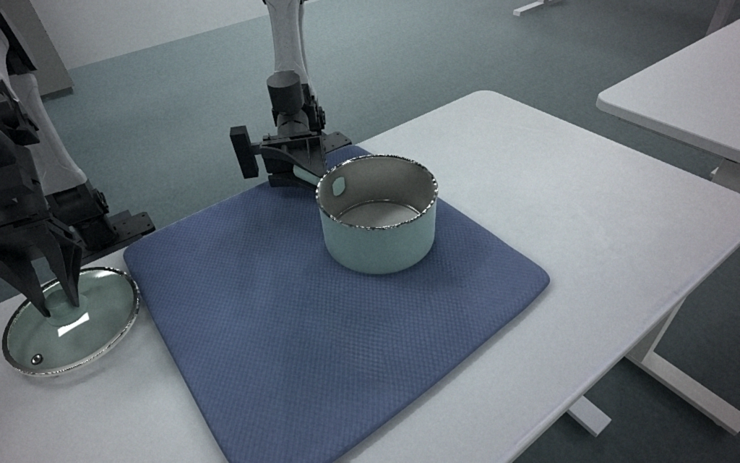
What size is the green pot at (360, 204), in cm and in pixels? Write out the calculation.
Real size ≈ 15.5 cm
Opposite edges: (321, 222), (435, 206)
Size in the image = √((435 - 321)² + (222 - 206)²) = 115 px
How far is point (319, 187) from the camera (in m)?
0.637
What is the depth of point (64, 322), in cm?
57.6
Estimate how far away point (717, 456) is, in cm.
113.0
